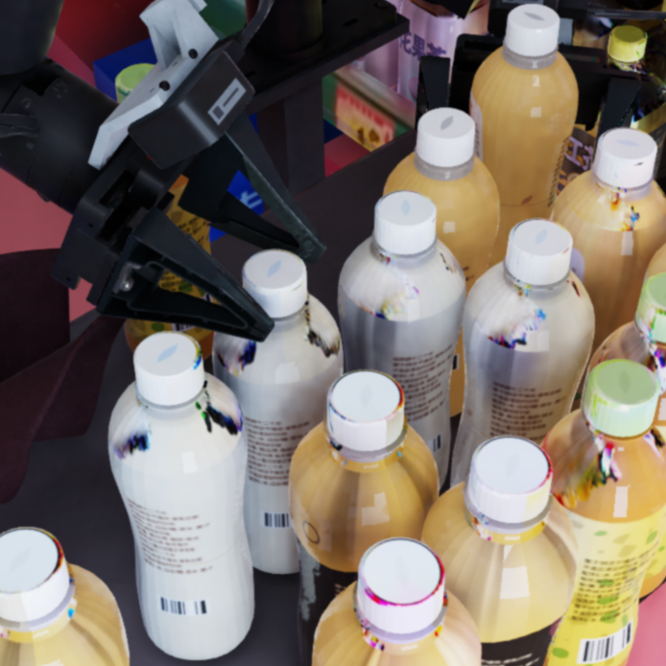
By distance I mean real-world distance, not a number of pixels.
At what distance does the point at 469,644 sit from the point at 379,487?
0.268 feet

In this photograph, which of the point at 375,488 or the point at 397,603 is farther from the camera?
the point at 375,488

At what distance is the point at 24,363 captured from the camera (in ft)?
2.631

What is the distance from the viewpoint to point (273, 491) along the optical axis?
703 mm

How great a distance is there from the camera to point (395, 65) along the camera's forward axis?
1.371 meters

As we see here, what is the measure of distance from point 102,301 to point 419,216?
0.530 ft

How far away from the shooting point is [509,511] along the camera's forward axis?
1.776 feet

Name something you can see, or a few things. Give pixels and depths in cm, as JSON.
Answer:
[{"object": "pale milk tea bottle", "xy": [202, 485], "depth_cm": 60.7}]

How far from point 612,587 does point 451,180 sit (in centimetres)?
23.0

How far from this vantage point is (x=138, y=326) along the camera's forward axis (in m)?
0.841

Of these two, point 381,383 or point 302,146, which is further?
point 302,146

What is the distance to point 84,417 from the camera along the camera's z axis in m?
0.790

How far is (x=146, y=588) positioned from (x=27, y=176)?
8.75 inches

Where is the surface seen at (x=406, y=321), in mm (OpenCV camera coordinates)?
(37, -6, 670)

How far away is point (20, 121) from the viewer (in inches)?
22.96

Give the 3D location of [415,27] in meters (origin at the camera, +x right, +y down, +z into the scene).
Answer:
(0.079, -0.295, 1.273)

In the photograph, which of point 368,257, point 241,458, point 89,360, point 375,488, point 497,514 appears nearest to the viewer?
point 497,514

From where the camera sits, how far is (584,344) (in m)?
0.666
